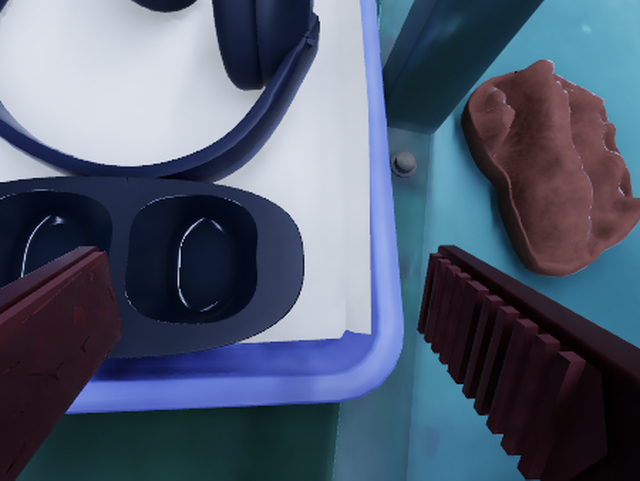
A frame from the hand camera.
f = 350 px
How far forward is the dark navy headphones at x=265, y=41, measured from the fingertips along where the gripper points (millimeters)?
The dark navy headphones at x=265, y=41 is 124 mm ahead.
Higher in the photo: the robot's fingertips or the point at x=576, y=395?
The robot's fingertips are higher in the photo.
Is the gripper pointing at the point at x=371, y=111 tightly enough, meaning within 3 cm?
No.
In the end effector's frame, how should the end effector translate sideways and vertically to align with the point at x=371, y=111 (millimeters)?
Move the gripper 54 mm right and 45 mm up.
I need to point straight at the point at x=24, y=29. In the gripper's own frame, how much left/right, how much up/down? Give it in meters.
Go 0.148 m left and 0.092 m up.
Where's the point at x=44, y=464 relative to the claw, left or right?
Left, no doubt.
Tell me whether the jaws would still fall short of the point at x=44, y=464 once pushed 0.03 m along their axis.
Yes.
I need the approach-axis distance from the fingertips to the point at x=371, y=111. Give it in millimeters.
It's 131 mm.
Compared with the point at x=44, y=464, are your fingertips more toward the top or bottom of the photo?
The fingertips are nearer the top of the photo than the point at x=44, y=464.
